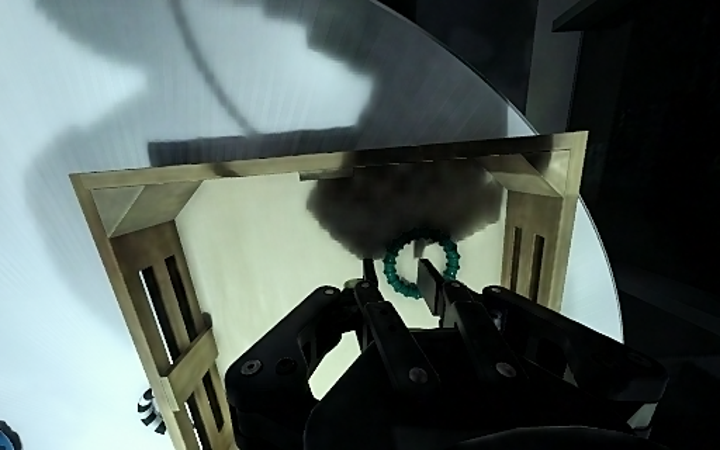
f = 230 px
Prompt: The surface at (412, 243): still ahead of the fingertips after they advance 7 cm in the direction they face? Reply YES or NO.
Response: NO

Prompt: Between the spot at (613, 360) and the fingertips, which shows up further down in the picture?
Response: the spot at (613, 360)

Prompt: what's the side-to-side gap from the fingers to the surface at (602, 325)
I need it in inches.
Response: right by 8.2

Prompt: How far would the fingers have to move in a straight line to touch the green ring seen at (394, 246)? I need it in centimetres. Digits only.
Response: 2.2

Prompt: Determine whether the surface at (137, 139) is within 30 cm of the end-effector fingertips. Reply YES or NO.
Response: YES

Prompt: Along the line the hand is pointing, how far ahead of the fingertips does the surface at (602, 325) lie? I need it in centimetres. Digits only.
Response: 3.4

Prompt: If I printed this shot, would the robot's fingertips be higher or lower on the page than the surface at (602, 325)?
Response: higher

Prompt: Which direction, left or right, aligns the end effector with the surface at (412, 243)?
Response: right

